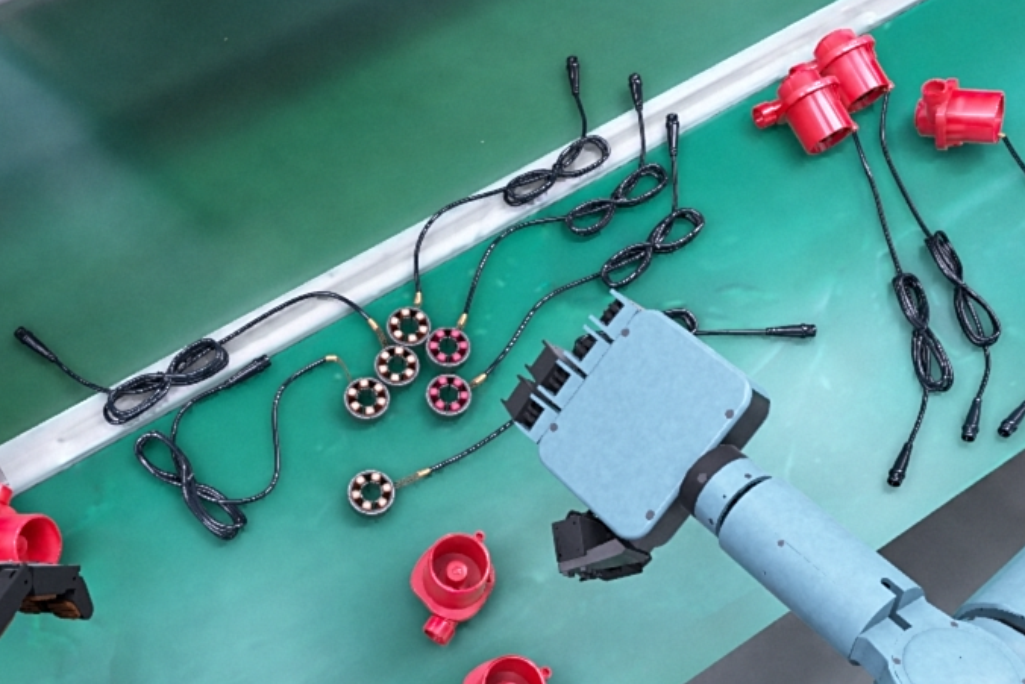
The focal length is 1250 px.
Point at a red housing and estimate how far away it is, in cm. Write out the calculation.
Position in the image: (983, 111)
Opposite edges: (917, 109), (1002, 124)
Size in the image = sqrt((1002 - 917)**2 + (124 - 109)**2) = 86 px
Actual size ~ 7.7 cm
Distance = focal length * actual size / size in the image = 1250 * 7.7 / 86 = 111.9 cm
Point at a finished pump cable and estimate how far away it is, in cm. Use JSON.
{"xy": [952, 261], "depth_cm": 108.1}
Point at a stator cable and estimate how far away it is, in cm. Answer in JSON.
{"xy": [158, 384], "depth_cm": 99.0}
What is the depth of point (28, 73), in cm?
113.8
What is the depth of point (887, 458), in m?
1.007
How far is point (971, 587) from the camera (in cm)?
175.7
